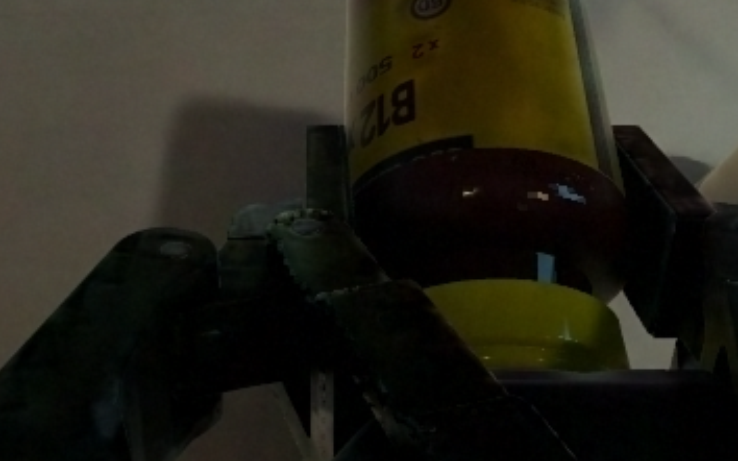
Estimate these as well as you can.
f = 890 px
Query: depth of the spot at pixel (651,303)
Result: 14.4 centimeters
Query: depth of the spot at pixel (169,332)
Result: 11.0 centimeters
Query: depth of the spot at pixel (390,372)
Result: 8.9 centimeters
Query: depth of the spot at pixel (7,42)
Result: 25.6 centimeters
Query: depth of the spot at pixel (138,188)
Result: 24.2 centimeters
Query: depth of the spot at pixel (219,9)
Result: 27.8 centimeters
